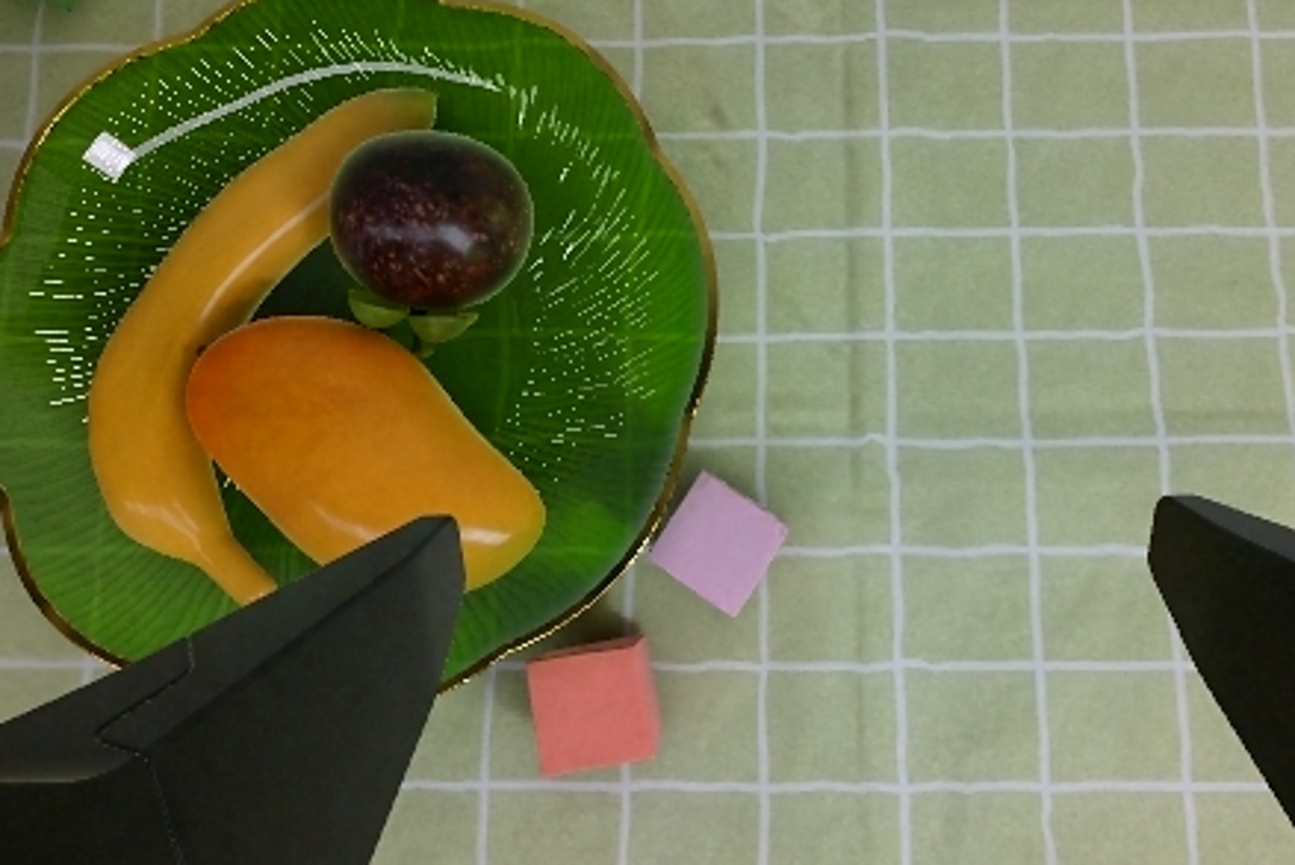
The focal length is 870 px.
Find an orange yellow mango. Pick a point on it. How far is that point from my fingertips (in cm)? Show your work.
Where the fingertips would meet: at (807, 545), depth ≈ 11.0 cm
Orange yellow mango: at (266, 405), depth ≈ 25.6 cm
Forward = object depth − fingertip depth = 25.6 − 11.0 = 14.6 cm
Right of the fingertips ≈ -14.7 cm
Down from the fingertips ≈ -1.4 cm
Distance = √(forward² + right² + down²) = √(14.6² + (-14.7)² + (-1.4)²) = 20.8 cm
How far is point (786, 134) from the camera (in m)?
0.332
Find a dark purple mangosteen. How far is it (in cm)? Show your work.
Location: (393, 231)
Edges: (348, 300), (498, 150)
Size in the image = √((498 − 348)² + (300 − 150)²) = 212 px
Physical size ≈ 6.8 cm
Depth = focal length × physical size / size in the image = 870 × 6.8 / 212 = 27.9 cm
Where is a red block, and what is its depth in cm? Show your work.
Location: (567, 704)
Edges: (583, 643), (604, 767)
Size in the image = √((604 − 583)² + (767 − 643)²) = 126 px
Physical size ≈ 3.7 cm
Depth = focal length × physical size / size in the image = 870 × 3.7 / 126 = 25.5 cm
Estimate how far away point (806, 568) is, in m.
0.305
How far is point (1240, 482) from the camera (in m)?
0.307
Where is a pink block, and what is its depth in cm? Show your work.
Location: (712, 547)
Edges: (675, 513), (763, 572)
Size in the image = √((763 − 675)² + (572 − 513)²) = 106 px
Physical size ≈ 3.3 cm
Depth = focal length × physical size / size in the image = 870 × 3.3 / 106 = 27.1 cm
